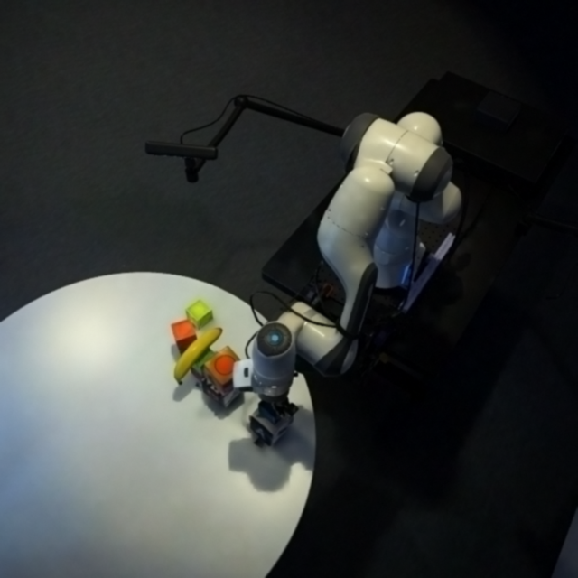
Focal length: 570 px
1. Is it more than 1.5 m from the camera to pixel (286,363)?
no
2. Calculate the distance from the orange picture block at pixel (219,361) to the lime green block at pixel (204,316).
I'd say 0.24 m.
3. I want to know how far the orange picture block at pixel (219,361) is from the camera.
I'd say 1.40 m.
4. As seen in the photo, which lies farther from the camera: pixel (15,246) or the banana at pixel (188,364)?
Pixel (15,246) is further.
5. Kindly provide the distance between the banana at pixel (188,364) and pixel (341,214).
Best guess: 0.62 m.
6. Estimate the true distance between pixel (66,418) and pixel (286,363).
I'd say 0.70 m.
